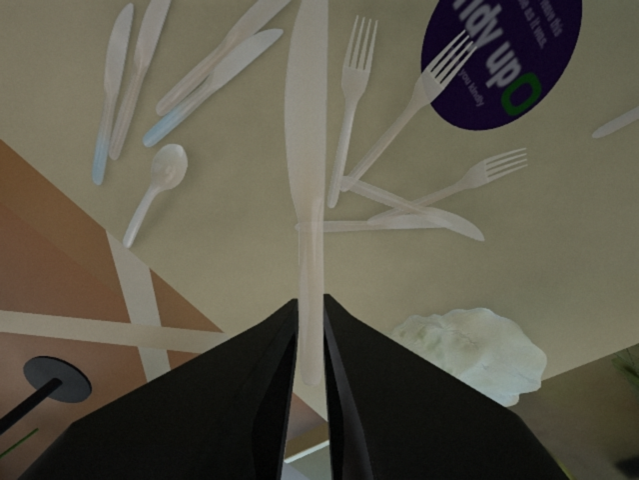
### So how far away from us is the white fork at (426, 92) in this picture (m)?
It's 0.183 metres away.

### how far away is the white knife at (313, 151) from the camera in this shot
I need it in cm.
8.0 centimetres, roughly.

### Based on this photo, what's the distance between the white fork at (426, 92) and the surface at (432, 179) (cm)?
Estimated: 7.5 centimetres.

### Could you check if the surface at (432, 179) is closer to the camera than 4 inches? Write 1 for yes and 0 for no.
0

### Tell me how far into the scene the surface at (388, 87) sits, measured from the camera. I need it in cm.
Estimated at 18.5 centimetres.

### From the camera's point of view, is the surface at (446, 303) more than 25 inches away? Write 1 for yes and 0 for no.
0

